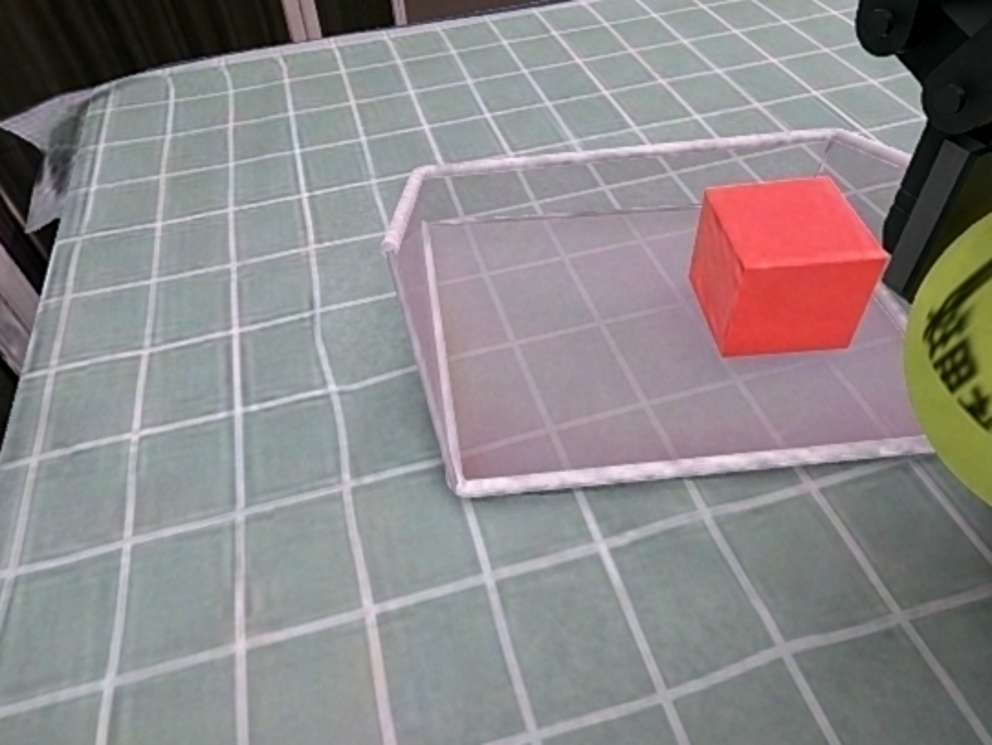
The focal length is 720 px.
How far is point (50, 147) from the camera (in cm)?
44.5
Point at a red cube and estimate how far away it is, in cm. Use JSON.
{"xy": [804, 276], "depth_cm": 25.3}
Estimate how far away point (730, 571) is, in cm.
22.5
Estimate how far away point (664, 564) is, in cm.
22.8
